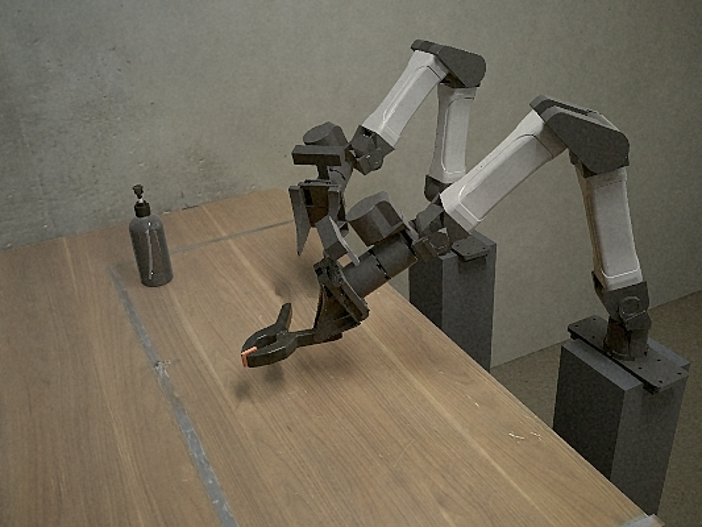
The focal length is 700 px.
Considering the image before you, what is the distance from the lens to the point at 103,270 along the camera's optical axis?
1507 mm

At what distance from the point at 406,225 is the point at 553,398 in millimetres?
1583

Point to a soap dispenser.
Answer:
(162, 273)

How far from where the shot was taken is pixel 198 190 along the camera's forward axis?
5.831 ft

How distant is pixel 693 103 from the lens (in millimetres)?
2463

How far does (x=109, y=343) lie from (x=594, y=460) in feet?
2.859

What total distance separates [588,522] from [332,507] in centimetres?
31.6

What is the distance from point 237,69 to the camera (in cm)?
170.1

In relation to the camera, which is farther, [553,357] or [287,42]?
[553,357]

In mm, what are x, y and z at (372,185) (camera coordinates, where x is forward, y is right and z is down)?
(2005, 60, -225)

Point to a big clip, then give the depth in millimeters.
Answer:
(277, 336), 1093 millimeters

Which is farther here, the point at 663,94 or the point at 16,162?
the point at 663,94

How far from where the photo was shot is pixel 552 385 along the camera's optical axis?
96.30 inches

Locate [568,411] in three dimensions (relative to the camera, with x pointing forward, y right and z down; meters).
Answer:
(1.218, 0.376, 0.257)

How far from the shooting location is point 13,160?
155.5 cm

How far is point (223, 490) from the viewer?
93.4 cm

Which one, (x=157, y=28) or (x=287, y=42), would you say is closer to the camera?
(x=157, y=28)

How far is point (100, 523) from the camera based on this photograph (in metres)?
0.895

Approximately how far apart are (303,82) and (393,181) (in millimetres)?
411
